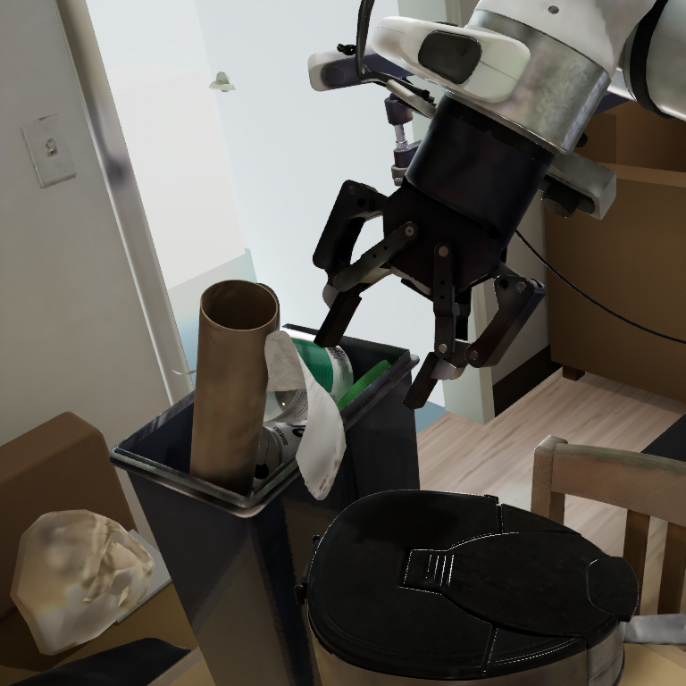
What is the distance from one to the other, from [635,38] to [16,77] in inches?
45.57

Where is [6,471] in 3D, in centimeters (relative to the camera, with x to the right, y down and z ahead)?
(-56.1, 21.4, 142.7)

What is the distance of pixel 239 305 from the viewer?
1.800 feet

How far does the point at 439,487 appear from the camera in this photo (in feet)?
7.664

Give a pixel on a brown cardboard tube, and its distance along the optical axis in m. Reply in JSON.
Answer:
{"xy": [248, 310], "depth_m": 0.550}

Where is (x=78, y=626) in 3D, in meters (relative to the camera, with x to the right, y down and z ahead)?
(-0.411, 0.440, 1.326)

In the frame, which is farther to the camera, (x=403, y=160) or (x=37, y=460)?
(x=37, y=460)

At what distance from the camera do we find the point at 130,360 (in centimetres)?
167.0

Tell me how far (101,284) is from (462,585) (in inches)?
47.38

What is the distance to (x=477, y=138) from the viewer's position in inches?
18.56

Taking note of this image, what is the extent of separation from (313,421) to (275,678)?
29.8 cm

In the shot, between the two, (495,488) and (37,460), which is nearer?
(37,460)

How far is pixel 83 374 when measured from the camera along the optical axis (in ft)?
5.273

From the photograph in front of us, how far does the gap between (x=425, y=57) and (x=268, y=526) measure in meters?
0.334

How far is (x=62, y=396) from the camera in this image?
1.589 meters

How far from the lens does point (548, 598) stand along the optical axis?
51.6 cm

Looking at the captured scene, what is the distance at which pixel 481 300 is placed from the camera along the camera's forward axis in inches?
93.85

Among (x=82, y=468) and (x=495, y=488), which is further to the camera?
(x=495, y=488)
